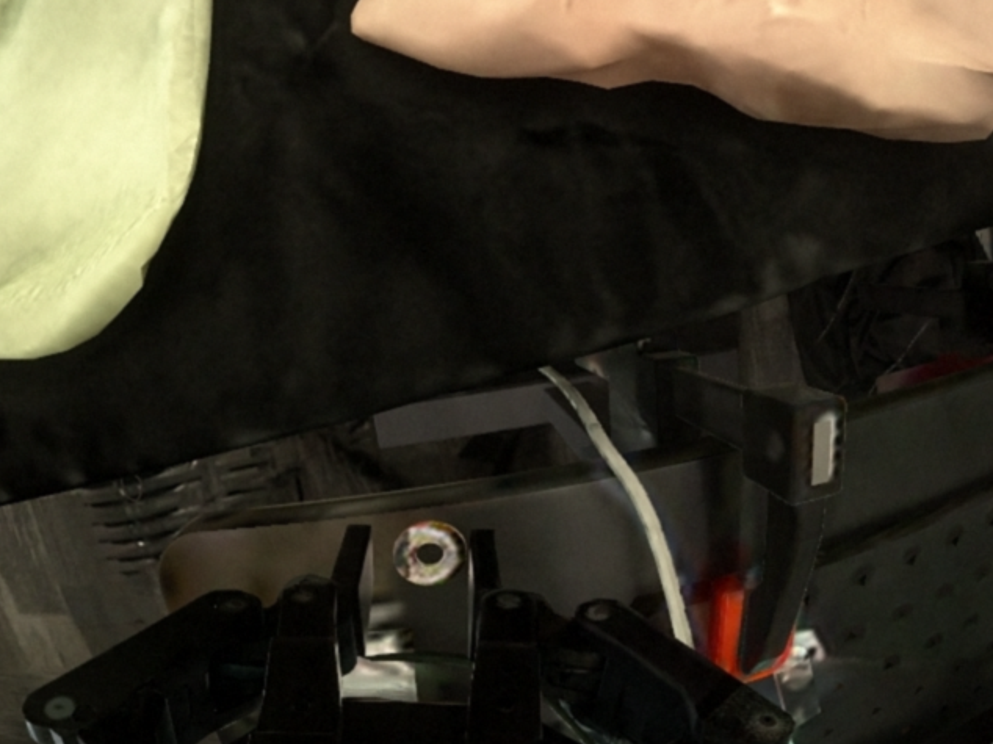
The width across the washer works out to 2.2 centimeters.
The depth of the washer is 17.2 centimeters.
